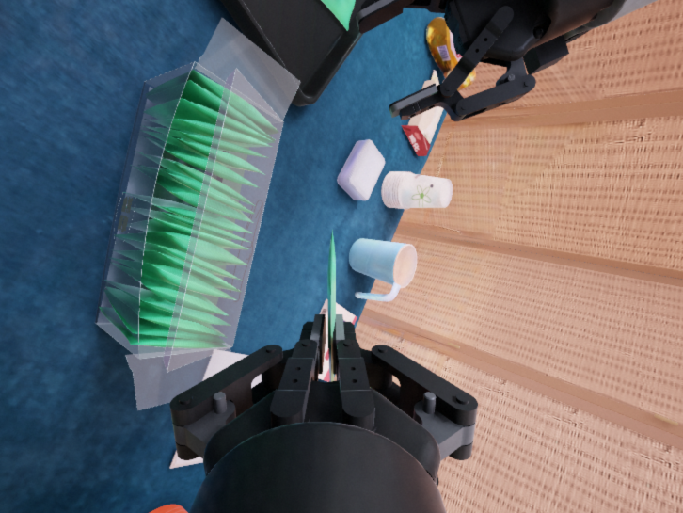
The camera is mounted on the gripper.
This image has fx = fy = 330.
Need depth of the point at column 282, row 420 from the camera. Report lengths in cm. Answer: 11.7 centimeters
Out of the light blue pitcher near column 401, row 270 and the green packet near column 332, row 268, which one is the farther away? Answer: the light blue pitcher
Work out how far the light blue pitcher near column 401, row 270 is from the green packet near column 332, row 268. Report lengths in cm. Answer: 42.6 centimeters
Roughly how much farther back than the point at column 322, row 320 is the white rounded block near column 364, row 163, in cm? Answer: 34.3 centimeters
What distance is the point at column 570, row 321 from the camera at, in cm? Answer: 101.1 centimeters
